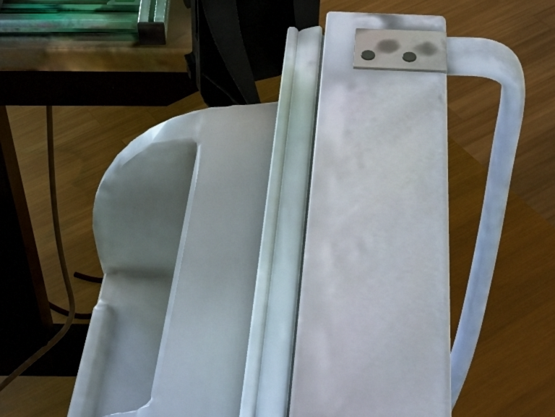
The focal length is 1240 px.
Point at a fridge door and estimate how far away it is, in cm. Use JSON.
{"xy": [264, 256], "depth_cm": 59.9}
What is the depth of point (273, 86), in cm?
246.9
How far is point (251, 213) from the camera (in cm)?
65.5
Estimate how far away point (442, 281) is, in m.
0.580
